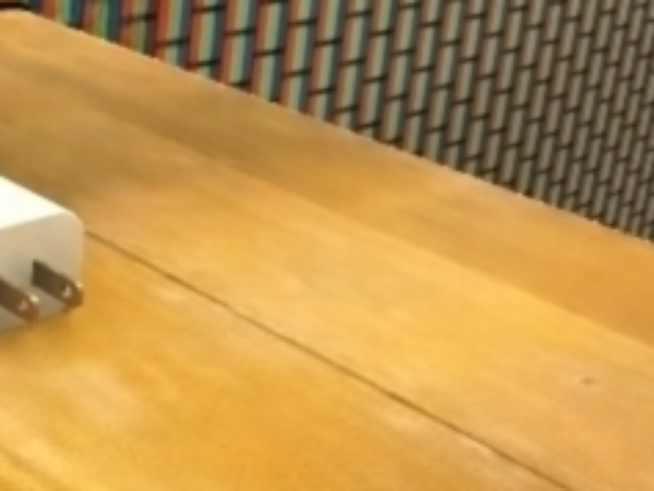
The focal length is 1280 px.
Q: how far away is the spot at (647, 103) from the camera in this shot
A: 1738 mm
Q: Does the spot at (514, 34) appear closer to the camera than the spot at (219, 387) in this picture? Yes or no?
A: no
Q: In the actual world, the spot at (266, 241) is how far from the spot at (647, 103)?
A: 1451 mm
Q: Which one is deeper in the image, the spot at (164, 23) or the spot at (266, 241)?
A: the spot at (164, 23)
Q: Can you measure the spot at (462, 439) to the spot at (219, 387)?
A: 51 mm
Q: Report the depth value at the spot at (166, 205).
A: 371 mm
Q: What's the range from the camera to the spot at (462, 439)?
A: 277 mm
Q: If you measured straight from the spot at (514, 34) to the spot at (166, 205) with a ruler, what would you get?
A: 1097 mm
